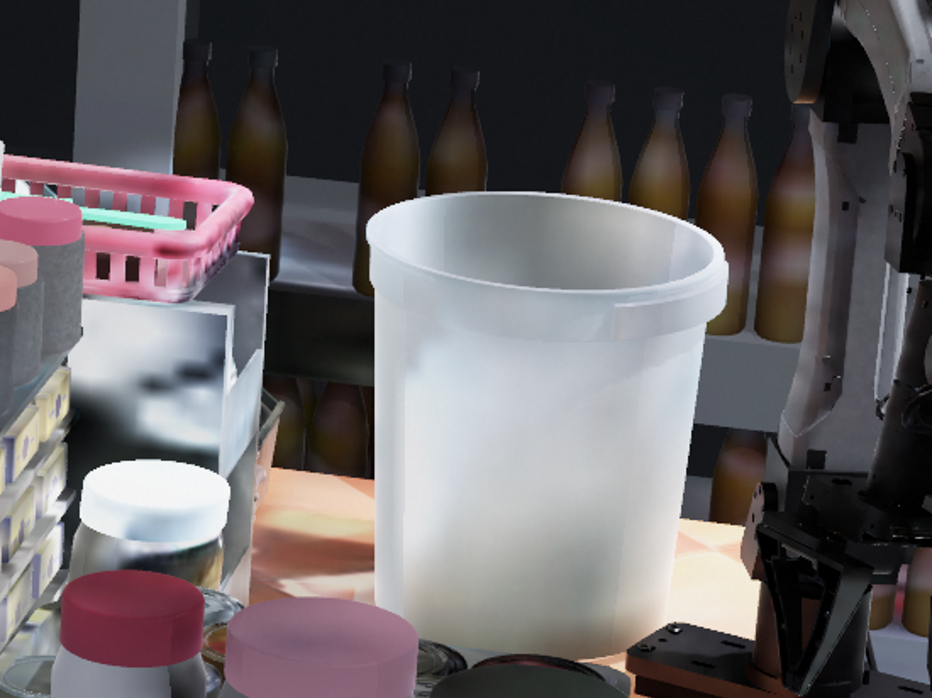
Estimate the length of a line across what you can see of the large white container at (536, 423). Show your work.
Real size: about 18.2 cm
Opposite edges: (374, 403), (689, 442)
Apparent size = sqrt((689 - 374)^2 + (442 - 403)^2) = 317 px
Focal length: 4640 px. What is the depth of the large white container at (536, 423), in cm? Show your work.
Distance = focal length * real size / apparent size = 4640 * 18.2 / 317 = 266.4 cm
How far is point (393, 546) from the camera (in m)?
2.68
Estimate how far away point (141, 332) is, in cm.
251.4
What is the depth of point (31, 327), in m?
2.40
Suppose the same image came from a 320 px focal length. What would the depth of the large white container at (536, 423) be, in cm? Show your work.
Distance = focal length * real size / apparent size = 320 * 18.2 / 317 = 18.4 cm
